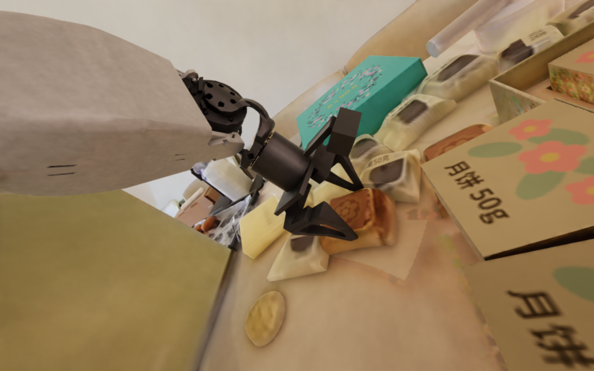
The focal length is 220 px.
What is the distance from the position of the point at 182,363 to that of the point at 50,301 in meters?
0.19

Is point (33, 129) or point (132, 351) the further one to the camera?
point (132, 351)

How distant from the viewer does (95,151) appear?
0.14 meters

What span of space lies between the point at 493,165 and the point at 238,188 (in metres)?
0.62

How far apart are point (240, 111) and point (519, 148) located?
0.772ft

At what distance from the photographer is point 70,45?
13.6cm

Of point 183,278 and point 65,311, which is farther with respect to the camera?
point 183,278

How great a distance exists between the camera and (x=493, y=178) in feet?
0.44

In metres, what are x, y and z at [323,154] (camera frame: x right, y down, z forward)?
(0.034, -0.039, 0.276)

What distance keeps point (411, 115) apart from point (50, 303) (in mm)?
544

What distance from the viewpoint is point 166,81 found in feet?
0.60

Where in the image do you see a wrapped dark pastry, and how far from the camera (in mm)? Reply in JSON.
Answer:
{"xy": [388, 178], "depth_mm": 297}

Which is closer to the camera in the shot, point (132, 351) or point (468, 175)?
point (468, 175)

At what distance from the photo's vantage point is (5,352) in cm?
22.2

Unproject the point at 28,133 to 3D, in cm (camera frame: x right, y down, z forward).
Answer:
(-13.6, -2.6, 11.0)

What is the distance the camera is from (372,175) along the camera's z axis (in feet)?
1.05

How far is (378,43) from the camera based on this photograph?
666mm

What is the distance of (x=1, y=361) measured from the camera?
0.22 meters
